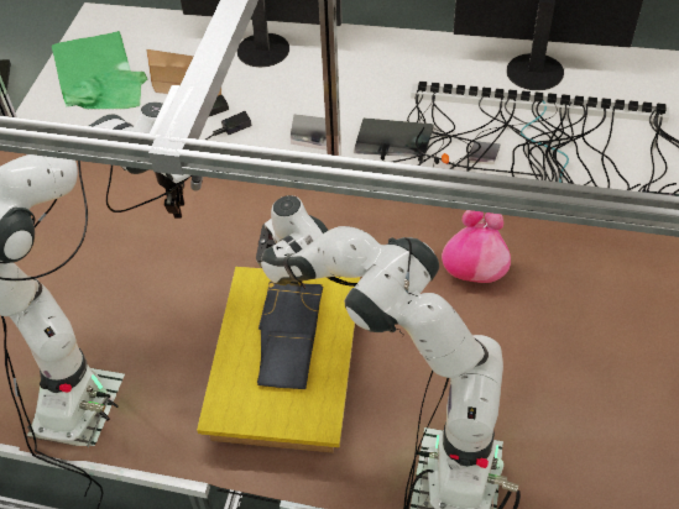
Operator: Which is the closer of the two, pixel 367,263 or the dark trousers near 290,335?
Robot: pixel 367,263
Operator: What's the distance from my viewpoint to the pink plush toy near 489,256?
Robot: roughly 253 cm
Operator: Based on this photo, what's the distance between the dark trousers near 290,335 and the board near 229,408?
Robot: roughly 26 cm
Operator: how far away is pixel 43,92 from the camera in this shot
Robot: roughly 327 cm
